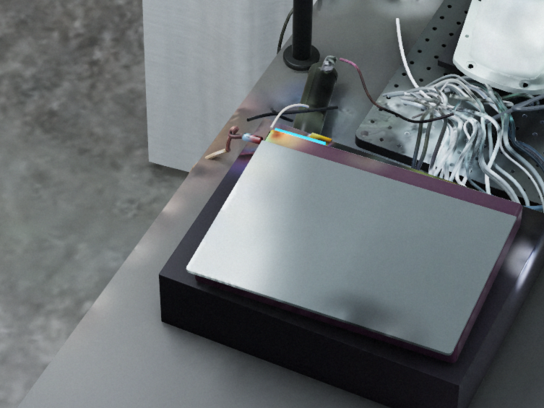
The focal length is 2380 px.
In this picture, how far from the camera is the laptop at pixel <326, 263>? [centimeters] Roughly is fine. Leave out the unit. 287
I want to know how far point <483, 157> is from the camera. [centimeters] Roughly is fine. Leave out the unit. 316
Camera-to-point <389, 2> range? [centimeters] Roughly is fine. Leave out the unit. 339
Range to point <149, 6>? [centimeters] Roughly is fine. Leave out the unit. 416
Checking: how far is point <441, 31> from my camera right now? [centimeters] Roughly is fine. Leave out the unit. 333
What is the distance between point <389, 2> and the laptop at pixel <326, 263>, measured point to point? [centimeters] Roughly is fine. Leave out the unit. 64
